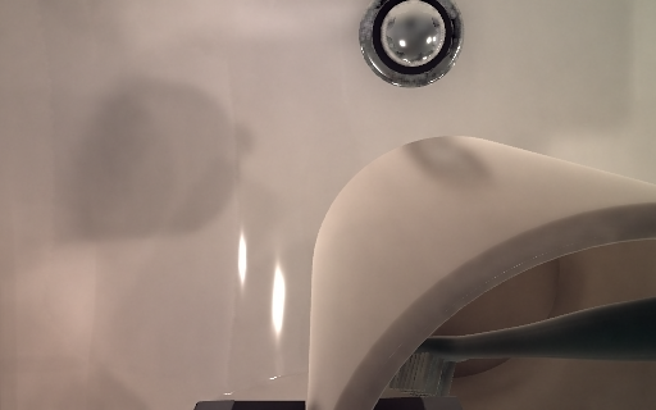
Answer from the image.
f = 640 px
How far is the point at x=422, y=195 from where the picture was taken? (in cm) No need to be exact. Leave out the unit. 10
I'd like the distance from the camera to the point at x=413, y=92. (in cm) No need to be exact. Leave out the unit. 38
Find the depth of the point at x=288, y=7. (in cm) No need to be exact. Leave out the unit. 37
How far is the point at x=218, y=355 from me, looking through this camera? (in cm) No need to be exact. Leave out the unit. 37
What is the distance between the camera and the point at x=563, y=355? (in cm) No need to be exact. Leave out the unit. 10
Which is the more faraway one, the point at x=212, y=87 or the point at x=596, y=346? point at x=212, y=87
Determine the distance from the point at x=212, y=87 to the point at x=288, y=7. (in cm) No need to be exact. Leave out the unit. 6
